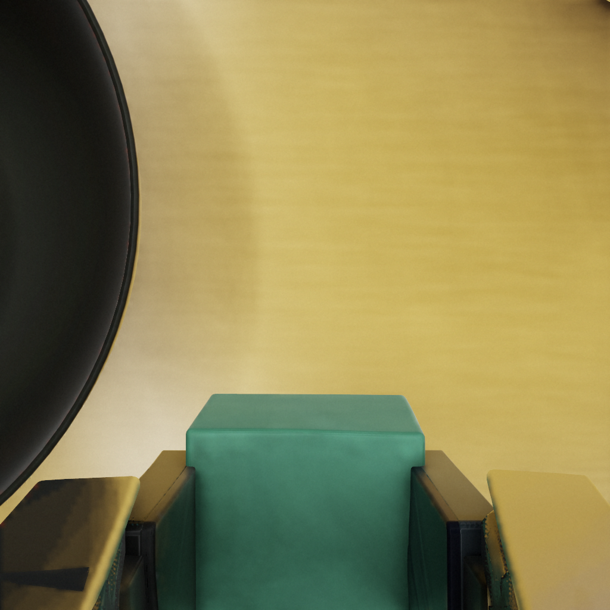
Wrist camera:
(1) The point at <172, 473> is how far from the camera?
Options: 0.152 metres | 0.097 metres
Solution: 0.097 metres
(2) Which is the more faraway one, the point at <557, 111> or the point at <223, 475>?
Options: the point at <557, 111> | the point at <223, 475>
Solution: the point at <557, 111>
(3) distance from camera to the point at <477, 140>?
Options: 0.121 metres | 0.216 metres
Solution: 0.216 metres
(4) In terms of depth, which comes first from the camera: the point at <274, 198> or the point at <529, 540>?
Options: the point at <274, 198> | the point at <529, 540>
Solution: the point at <529, 540>
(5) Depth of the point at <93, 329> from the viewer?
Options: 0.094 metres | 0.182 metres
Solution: 0.182 metres
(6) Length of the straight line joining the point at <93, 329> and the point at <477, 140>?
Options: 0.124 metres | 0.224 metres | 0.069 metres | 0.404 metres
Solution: 0.124 metres
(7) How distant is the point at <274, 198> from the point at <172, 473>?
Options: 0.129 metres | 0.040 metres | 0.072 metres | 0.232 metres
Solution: 0.129 metres
